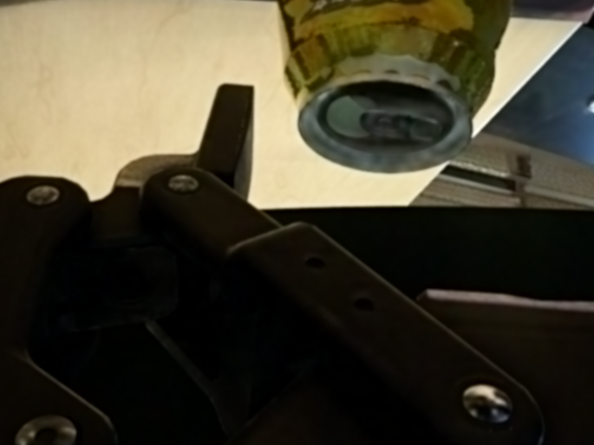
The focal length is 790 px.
Query: Give me the direct distance from the spot at pixel <228, 392> to the yellow can @ <379, 84>.
Result: approx 13.6 cm
Query: Give me the depth of the yellow can @ <379, 84>.
Result: Estimated at 22.5 cm.
Query: From where this photo was taken, how far away is the spot at pixel <45, 262>?
Result: Approximately 9.9 cm.
Query: Work out how far the spot at pixel <530, 45> is from the camera's viewpoint.
Result: About 38.4 cm from the camera.
Query: Looking at this photo, is the spot at pixel <580, 362> or the spot at pixel <271, 142> farther from where the picture was taken?
Result: Farther: the spot at pixel <271, 142>
